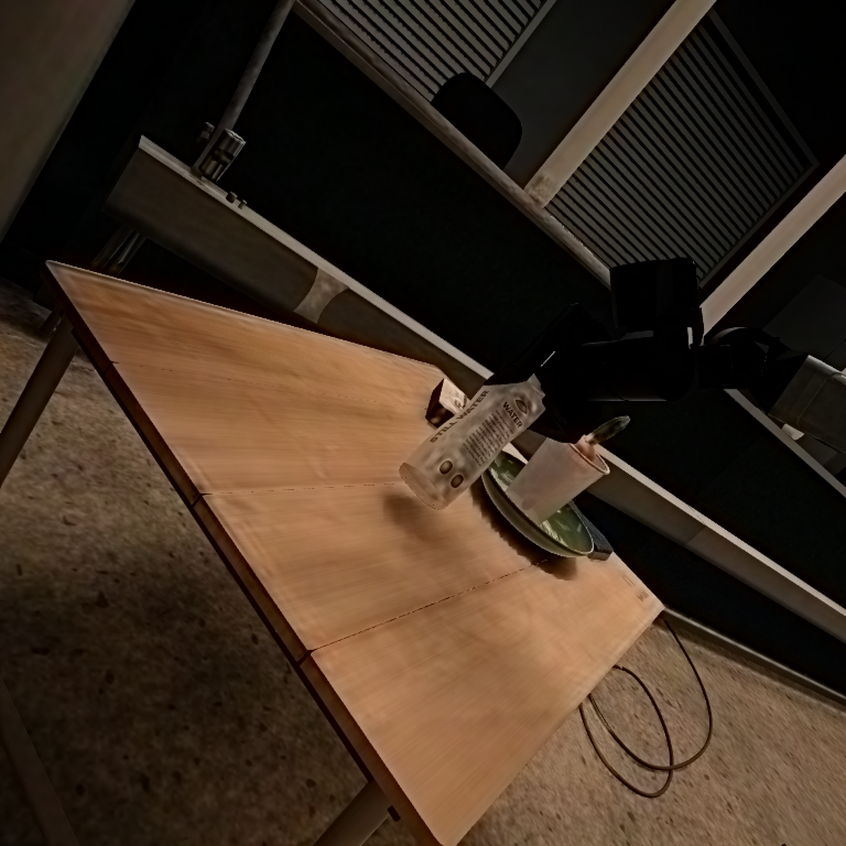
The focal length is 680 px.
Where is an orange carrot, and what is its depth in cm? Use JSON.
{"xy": [584, 442], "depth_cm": 88.1}
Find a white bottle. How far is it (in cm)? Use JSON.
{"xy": [467, 451], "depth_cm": 69.2}
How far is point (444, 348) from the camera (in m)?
1.553
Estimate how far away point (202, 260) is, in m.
1.276
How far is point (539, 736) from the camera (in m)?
0.564
